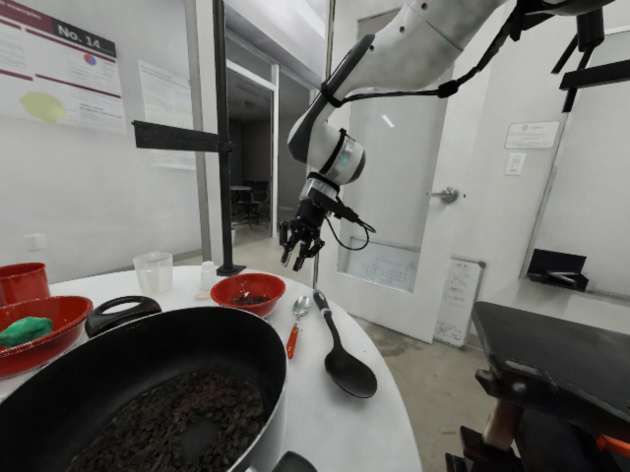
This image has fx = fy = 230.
[request] depth from camera for the point at (x=275, y=450)
[millimetres]
[reply] 211
[request] Please tell me the depth of the point at (x=549, y=462) as seen from the camera. [millimetres]
[reply] 142
[request] what is distance of the black spoon at (x=340, y=374) to the camera
[millimetres]
[reply] 362
